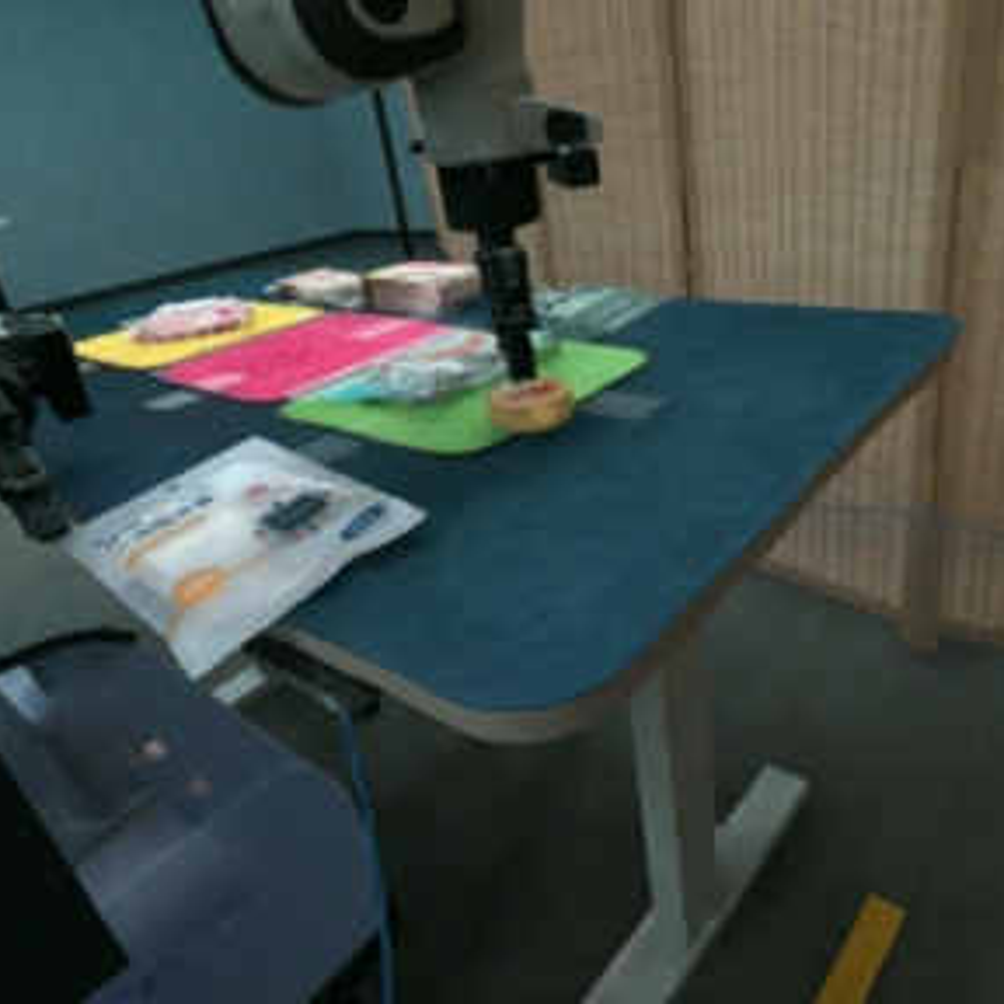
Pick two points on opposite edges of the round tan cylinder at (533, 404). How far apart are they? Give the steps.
True size ≈ 7.6 cm
Edge pixels: (484, 404), (574, 404)
Apparent size = 574 − 484 = 90 px
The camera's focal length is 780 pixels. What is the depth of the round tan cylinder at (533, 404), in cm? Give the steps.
Depth = focal length × true size ÷ apparent size = 780 × 7.6 ÷ 90 = 65.9 cm
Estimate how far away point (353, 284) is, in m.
1.235
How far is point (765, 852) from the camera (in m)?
1.106
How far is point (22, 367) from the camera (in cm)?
64.7
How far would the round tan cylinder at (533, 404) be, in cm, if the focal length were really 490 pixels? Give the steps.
Depth = focal length × true size ÷ apparent size = 490 × 7.6 ÷ 90 = 41.4 cm
